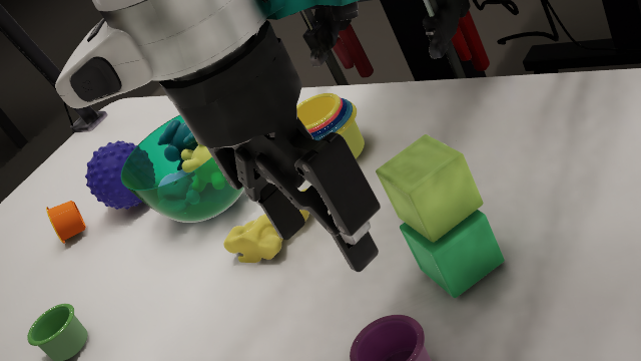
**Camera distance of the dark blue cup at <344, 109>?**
~845 mm

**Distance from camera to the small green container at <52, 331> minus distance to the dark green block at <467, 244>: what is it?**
~209 mm

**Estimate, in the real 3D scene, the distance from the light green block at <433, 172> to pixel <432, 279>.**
~112 mm

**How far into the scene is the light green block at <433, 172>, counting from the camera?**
~598 mm

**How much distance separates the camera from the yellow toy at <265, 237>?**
~783 mm

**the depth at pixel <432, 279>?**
~665 mm

